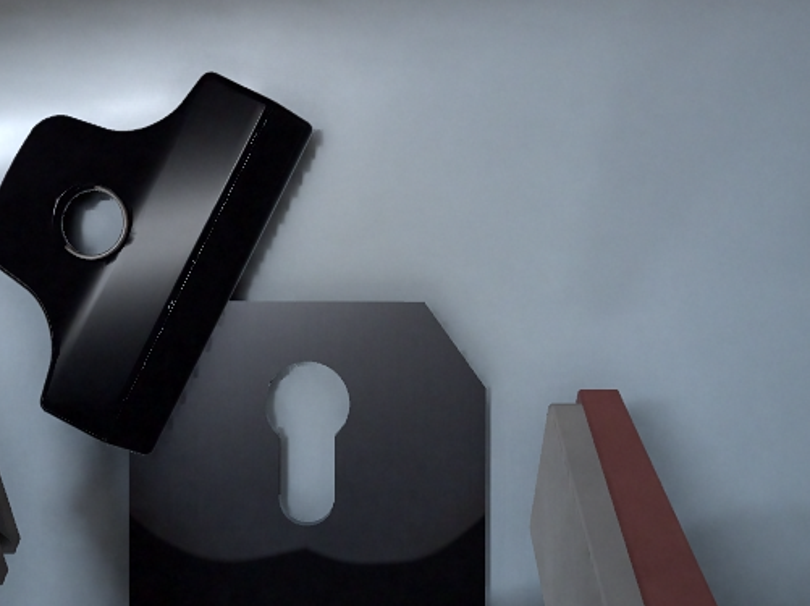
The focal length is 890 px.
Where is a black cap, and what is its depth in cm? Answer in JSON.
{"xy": [152, 288], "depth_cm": 10.4}
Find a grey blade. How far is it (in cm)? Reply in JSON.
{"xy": [236, 577], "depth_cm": 10.9}
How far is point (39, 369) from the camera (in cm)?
11.1
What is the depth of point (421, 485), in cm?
10.9
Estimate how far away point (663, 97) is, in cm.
11.0
